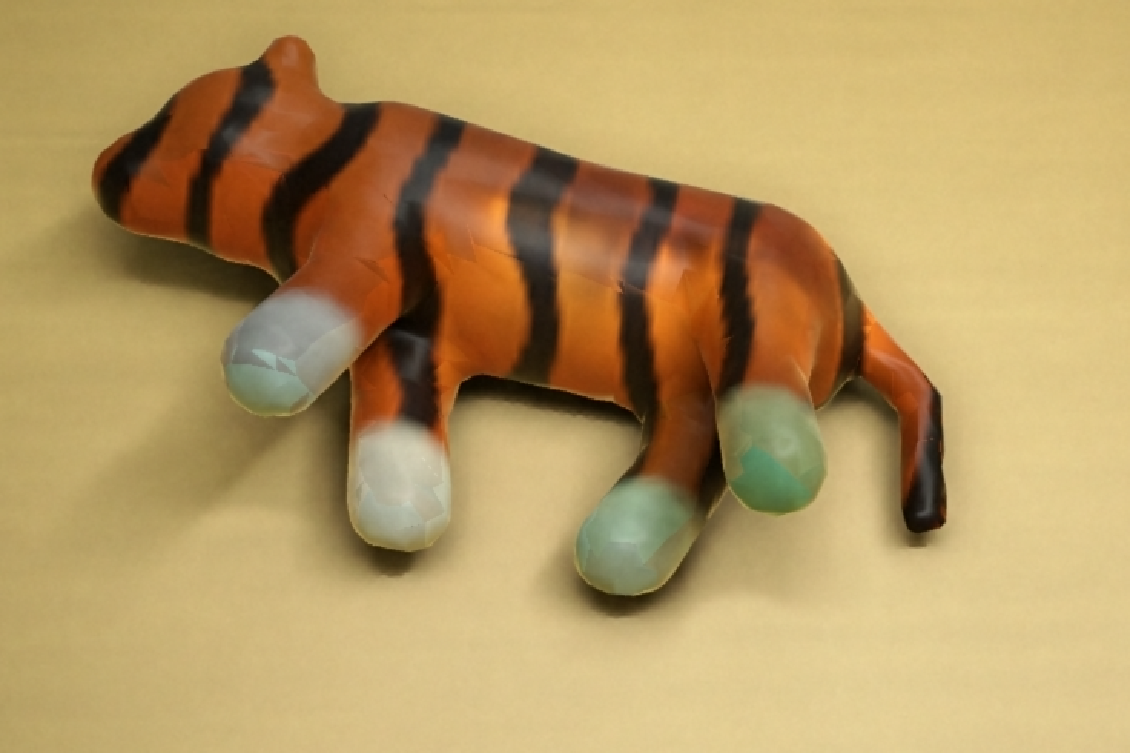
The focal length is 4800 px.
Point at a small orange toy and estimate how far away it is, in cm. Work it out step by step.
Pixel: (647, 306)
Edges: (99, 207), (947, 506)
Size in the image = √((947 - 99)² + (506 - 207)²) = 899 px
True size ≈ 8.7 cm
Depth = focal length · true size / size in the image = 4800 · 8.7 / 899 = 46.5 cm
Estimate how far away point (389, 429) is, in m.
0.449
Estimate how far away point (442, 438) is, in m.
0.452
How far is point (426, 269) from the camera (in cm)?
45.4
